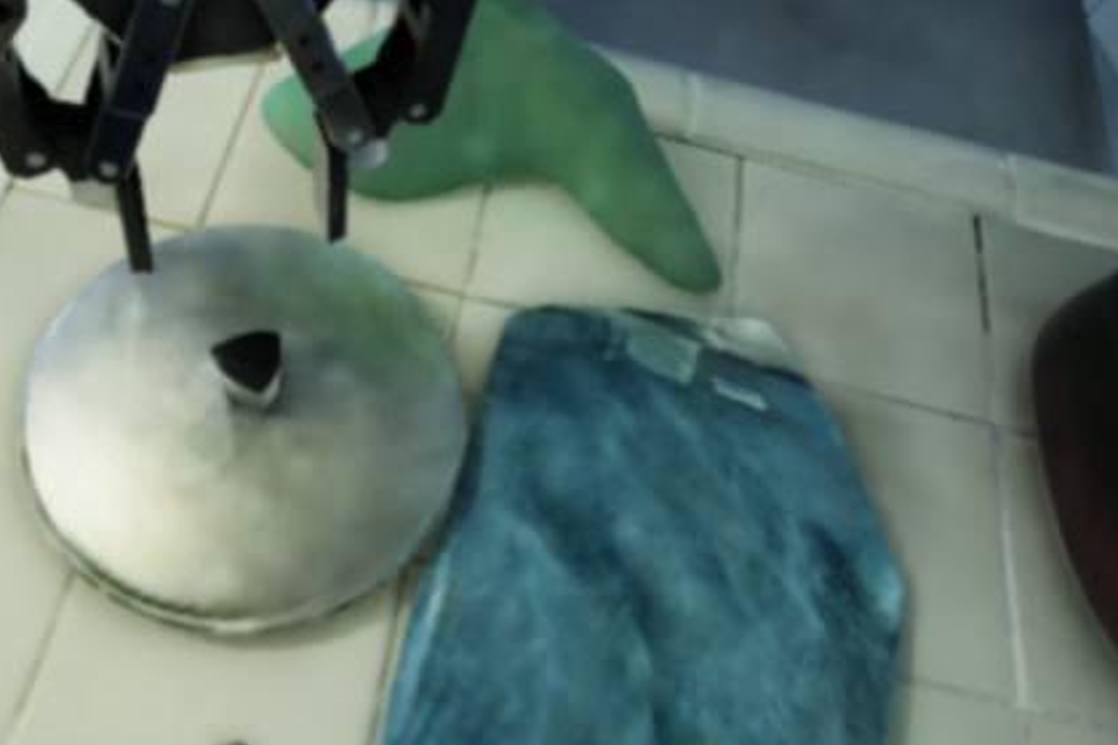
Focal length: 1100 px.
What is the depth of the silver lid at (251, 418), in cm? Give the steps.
Real span ≈ 15.5 cm
Opposite edges: (88, 583), (394, 276)
Apparent span = √((394 - 88)² + (583 - 276)²) = 433 px
Depth = focal length · real span / apparent span = 1100 · 15.5 / 433 = 39.4 cm
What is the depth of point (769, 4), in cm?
191.6
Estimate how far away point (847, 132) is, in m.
0.521
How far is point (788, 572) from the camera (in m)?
0.384
